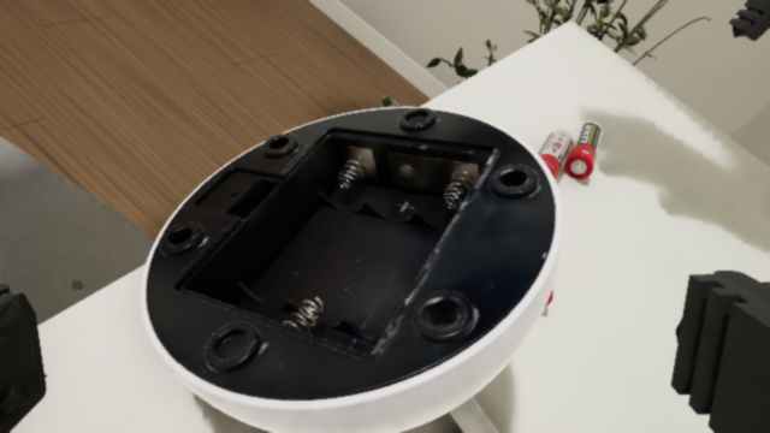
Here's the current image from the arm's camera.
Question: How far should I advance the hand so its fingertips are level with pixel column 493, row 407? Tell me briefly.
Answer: Estimated 7.0 cm.

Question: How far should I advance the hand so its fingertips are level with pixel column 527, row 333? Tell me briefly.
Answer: Estimated 1.9 cm.

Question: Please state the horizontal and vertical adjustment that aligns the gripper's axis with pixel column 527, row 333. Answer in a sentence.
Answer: Go 2.7 cm right and 1.1 cm down.

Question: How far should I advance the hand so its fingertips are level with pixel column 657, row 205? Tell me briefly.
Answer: Estimated 22.0 cm.

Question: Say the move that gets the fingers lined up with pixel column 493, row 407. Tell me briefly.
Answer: About 3.6 cm right and 6.3 cm down.

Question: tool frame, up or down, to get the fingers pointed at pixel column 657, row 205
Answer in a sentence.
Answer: Move the gripper down.

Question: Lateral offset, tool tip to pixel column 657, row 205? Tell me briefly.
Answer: 16.2 cm right to line up with pixel column 657, row 205.

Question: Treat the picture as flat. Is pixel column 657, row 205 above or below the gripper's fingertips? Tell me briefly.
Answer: Pixel column 657, row 205 appears above the gripper's fingertips in the picture.

